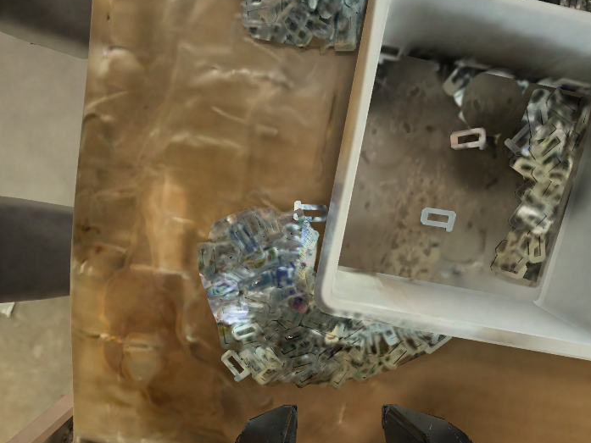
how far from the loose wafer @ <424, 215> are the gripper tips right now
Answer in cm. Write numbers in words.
Seven centimetres
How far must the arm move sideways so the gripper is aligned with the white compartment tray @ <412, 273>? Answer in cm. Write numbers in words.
Right: three centimetres
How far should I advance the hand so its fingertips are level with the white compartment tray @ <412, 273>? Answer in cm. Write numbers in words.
Five centimetres
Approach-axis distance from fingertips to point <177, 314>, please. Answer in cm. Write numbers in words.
Six centimetres
